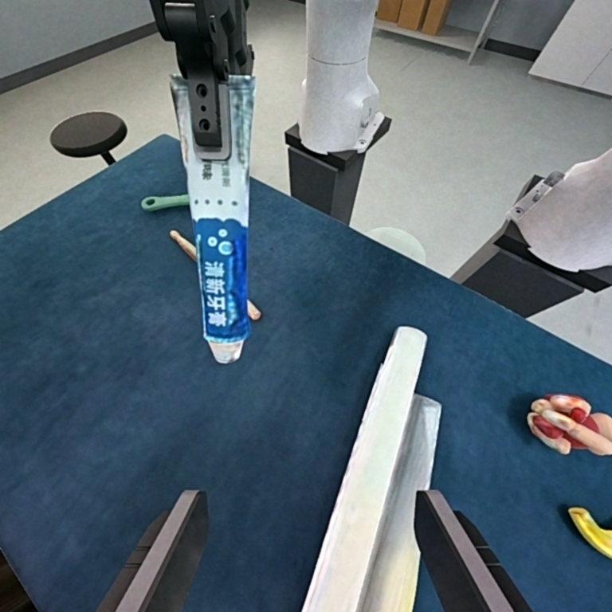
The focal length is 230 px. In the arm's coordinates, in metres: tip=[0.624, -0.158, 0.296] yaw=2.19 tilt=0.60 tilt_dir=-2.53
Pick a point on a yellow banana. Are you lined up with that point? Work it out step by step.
Yellow banana: pixel (606, 544)
Going straight down, the gripper lands at: (306, 444)
Gap right in the image ≈ 0.299 m
Gap up in the image ≈ -0.085 m
Image right, in the arm's axes = (cos(yaw), sin(yaw)) = (cos(2.19), sin(2.19)) = (-0.580, 0.814)
Image up, in the arm's axes = (-sin(yaw), cos(yaw)) = (-0.814, -0.580)
Move = gap right * image right + gap up * image up = 0.299 * (-0.580, 0.814) + (-0.085) * (-0.814, -0.580) = (-0.104, 0.293) m
Goal = tip + move = (0.624, -0.158) + (-0.104, 0.293) = (0.520, 0.135) m
Distance to move = sqrt((-0.104)^2 + 0.293^2) = 0.311 m
Lined up (within 0.02 m)? 0.311 >= 0.02, so no
